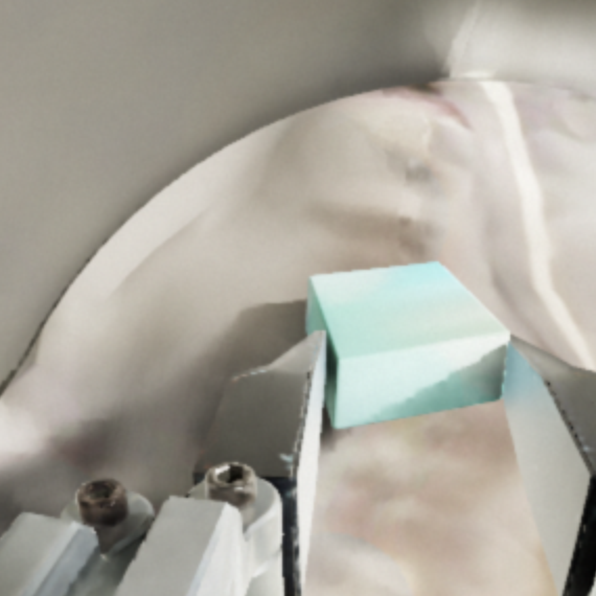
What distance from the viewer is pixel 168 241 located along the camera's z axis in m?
0.218

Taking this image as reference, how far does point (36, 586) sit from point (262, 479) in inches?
1.19

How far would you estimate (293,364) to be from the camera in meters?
0.105

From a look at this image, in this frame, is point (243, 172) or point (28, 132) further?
point (243, 172)

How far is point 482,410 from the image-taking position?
0.150m

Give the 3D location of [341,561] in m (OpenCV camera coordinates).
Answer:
(0.010, 0.062, 0.153)

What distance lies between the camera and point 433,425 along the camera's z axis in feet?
0.496

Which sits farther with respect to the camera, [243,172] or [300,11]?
[243,172]

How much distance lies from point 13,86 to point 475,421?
0.443 feet

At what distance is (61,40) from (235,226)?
82mm

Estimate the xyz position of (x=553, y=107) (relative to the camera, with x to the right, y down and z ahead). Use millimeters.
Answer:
(87, -65, 216)

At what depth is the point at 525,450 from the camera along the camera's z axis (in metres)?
0.103

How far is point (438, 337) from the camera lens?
121mm

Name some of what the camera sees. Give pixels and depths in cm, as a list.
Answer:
- pale turquoise box (400, 333): 12.5 cm

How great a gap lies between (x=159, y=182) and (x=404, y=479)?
0.124 meters

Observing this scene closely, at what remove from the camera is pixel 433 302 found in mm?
136

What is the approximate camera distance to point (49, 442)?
6.77 inches
